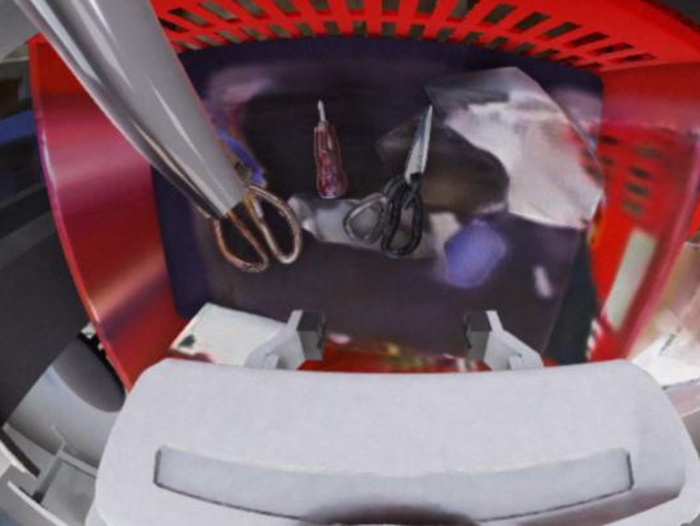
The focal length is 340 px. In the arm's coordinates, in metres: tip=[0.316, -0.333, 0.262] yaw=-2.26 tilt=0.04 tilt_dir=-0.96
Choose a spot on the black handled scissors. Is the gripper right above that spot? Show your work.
Black handled scissors: pixel (413, 170)
Spot straight below the gripper: (395, 200)
Gap right in the image: about 0.018 m
Gap up in the image: about 0.029 m
Image right, in the arm's axes = (cos(yaw), sin(yaw)) = (cos(-2.26), sin(-2.26)) = (-0.636, -0.772)
Image up, in the arm's axes = (-sin(yaw), cos(yaw)) = (0.772, -0.636)
Move = gap right * image right + gap up * image up = 0.018 * (-0.636, -0.772) + 0.029 * (0.772, -0.636) = (0.011, -0.032) m
Goal = tip + move = (0.316, -0.333) + (0.011, -0.032) = (0.327, -0.365) m
Length of the move = sqrt(0.011^2 + (-0.032)^2) = 0.034 m
Lined up (within 0.02 m)? 0.034 >= 0.02, so no
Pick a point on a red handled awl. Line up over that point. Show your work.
Red handled awl: pixel (331, 166)
Spot straight below the gripper: (395, 200)
Gap right in the image: about -0.060 m
Gap up in the image: about 0.038 m
Image right, in the arm's axes = (cos(yaw), sin(yaw)) = (cos(-2.26), sin(-2.26)) = (-0.636, -0.772)
Image up, in the arm's axes = (-sin(yaw), cos(yaw)) = (0.772, -0.636)
Move = gap right * image right + gap up * image up = -0.060 * (-0.636, -0.772) + 0.038 * (0.772, -0.636) = (0.067, 0.022) m
Goal = tip + move = (0.316, -0.333) + (0.067, 0.022) = (0.383, -0.311) m
Length of the move = sqrt(0.067^2 + 0.022^2) = 0.071 m
Lined up before moving (within 0.02 m)? 0.071 >= 0.02, so no
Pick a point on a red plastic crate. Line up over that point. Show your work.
Red plastic crate: pixel (623, 261)
Spot straight below the gripper: (395, 200)
Gap right in the image: about 0.245 m
Gap up in the image: about -0.040 m
Image right, in the arm's axes = (cos(yaw), sin(yaw)) = (cos(-2.26), sin(-2.26)) = (-0.636, -0.772)
Image up, in the arm's axes = (-sin(yaw), cos(yaw)) = (0.772, -0.636)
Move = gap right * image right + gap up * image up = 0.245 * (-0.636, -0.772) + (-0.040) * (0.772, -0.636) = (-0.187, -0.164) m
Goal = tip + move = (0.316, -0.333) + (-0.187, -0.164) = (0.129, -0.497) m
Length of the move = sqrt((-0.187)^2 + (-0.164)^2) = 0.249 m
Lined up before moving (within 0.02 m)? 0.249 >= 0.02, so no
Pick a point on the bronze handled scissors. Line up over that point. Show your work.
Bronze handled scissors: pixel (252, 197)
Spot straight below the gripper: (395, 200)
Gap right in the image: about -0.153 m
Gap up in the image: about 0.006 m
Image right, in the arm's axes = (cos(yaw), sin(yaw)) = (cos(-2.26), sin(-2.26)) = (-0.636, -0.772)
Image up, in the arm's axes = (-sin(yaw), cos(yaw)) = (0.772, -0.636)
Move = gap right * image right + gap up * image up = -0.153 * (-0.636, -0.772) + 0.006 * (0.772, -0.636) = (0.102, 0.114) m
Goal = tip + move = (0.316, -0.333) + (0.102, 0.114) = (0.418, -0.219) m
Length of the move = sqrt(0.102^2 + 0.114^2) = 0.153 m
Lined up before moving (within 0.02 m)? 0.153 >= 0.02, so no
